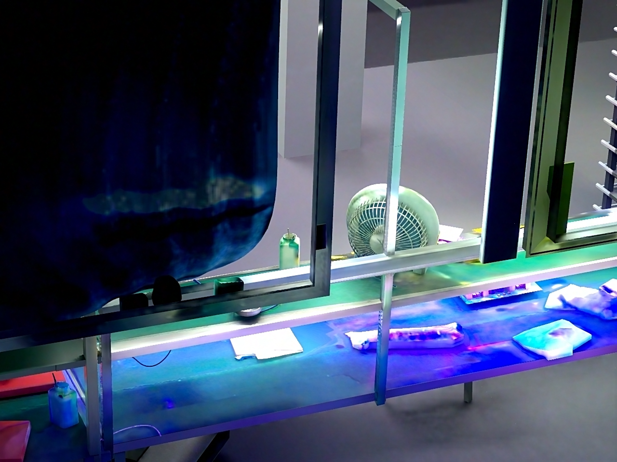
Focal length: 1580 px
The distance between the camera and the crumpled cyan cloth at pixel (x=554, y=338) comes out to 459 centimeters.
The distance from the camera to the small blue bottle at pixel (x=57, y=398) is 414 centimeters.
The distance between the camera and the long wrapped package at pixel (x=452, y=335) comes out to 461 centimeters.
The camera sees the white cloth at pixel (x=575, y=298) at a depth of 485 centimeters.
Measured from the camera, the farther of the spot at pixel (x=208, y=388) and the spot at pixel (x=173, y=163) is the spot at pixel (x=208, y=388).
